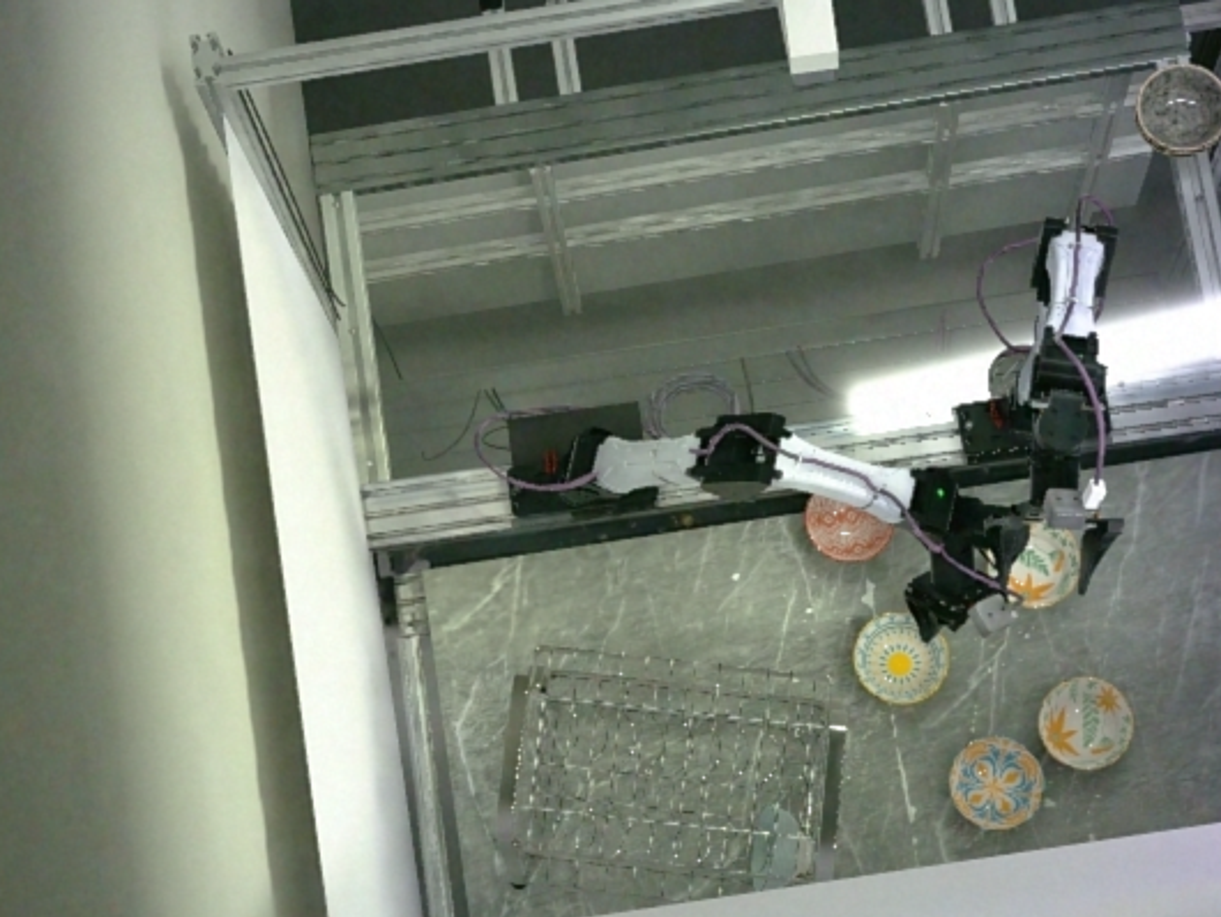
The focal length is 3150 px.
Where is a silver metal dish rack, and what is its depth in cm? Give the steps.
Position in the image: (519, 722)
Endpoints: (502, 764), (840, 795)
Span in pixels = sqrt((840 - 502)**2 + (795 - 764)**2) = 339 px
Physical span ~ 40.0 cm
Distance = focal length * physical span / span in pixels = 3150 * 40.0 / 339 = 371.7 cm
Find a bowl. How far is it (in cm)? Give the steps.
Position in the image: (1201, 100)
Endpoints: (1182, 64), (1182, 149)
Span in pixels = 149 - 64 = 85 px
Physical span ~ 11.4 cm
Distance = focal length * physical span / span in pixels = 3150 * 11.4 / 85 = 422.5 cm
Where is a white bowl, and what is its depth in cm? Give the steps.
Position in the image: (1100, 738)
Endpoints: (1039, 723), (1133, 723)
Span in pixels = 1133 - 1039 = 94 px
Physical span ~ 12.0 cm
Distance = focal length * physical span / span in pixels = 3150 * 12.0 / 94 = 402.1 cm
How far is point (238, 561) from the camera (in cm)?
344.4
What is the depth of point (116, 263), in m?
2.89
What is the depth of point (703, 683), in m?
4.16
